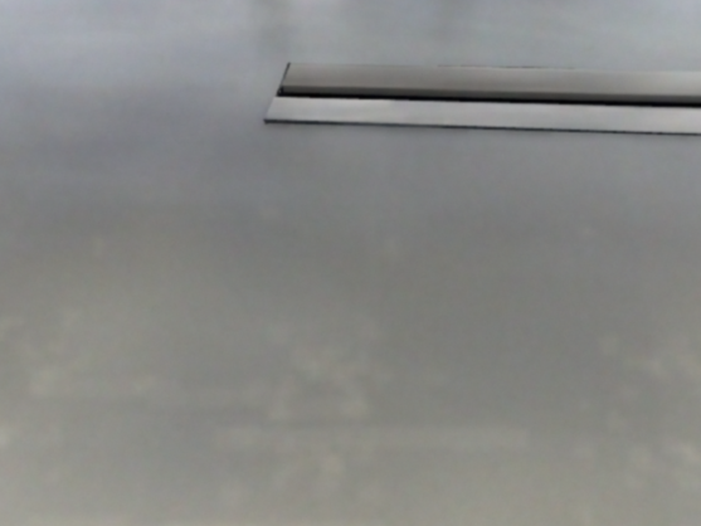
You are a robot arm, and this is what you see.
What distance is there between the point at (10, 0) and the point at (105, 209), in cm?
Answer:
60.5 centimeters
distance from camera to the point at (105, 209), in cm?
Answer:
43.9 centimeters
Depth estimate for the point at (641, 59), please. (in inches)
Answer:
24.3 inches
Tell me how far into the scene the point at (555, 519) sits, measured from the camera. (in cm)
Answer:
24.5 centimeters
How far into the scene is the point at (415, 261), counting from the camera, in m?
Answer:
0.380 meters
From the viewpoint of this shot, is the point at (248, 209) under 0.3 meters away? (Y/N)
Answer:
N
